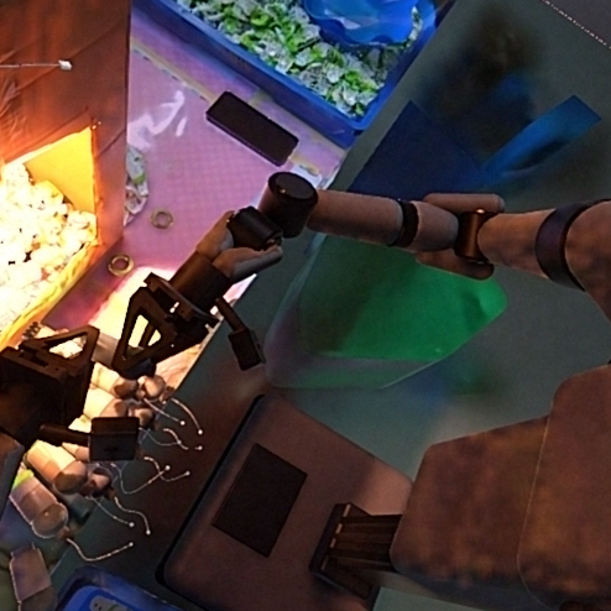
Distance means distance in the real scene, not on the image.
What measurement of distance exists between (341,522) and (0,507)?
868 mm

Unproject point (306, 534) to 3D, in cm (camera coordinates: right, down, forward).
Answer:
(0.5, 52.3, 126.0)

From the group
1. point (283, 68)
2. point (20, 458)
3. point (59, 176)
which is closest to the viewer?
point (20, 458)

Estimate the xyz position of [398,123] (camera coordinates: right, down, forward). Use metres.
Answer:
(0.318, -0.622, 1.721)

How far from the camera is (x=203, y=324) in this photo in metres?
0.58

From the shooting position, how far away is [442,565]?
56.0cm

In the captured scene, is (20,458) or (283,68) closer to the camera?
(20,458)

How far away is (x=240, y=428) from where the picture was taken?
1391mm

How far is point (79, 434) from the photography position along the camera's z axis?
0.49 m

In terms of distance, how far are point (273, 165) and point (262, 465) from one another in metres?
0.71

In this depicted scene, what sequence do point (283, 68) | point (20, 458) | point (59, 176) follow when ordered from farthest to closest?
point (283, 68)
point (59, 176)
point (20, 458)

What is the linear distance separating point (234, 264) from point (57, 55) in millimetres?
249

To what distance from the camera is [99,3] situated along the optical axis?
39.5 centimetres

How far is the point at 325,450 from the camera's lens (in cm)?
134.3

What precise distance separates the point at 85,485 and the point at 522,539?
472 mm

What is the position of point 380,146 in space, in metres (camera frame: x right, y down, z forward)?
(0.245, -0.520, 1.656)

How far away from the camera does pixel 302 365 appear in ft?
4.45

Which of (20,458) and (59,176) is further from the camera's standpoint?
(59,176)

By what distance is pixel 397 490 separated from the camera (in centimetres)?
136.4

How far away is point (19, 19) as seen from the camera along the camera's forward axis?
0.33m

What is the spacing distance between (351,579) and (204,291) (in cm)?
88.8

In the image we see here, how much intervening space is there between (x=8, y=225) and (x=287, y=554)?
91.2 cm
